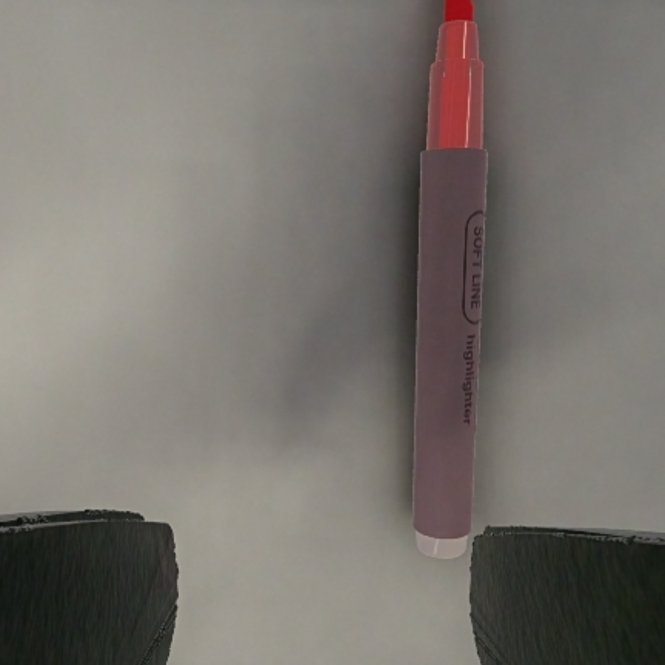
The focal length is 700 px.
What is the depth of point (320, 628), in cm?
14.2
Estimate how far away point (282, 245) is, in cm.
13.1
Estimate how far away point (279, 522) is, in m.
0.14
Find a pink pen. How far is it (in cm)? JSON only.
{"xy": [461, 160], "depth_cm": 11.9}
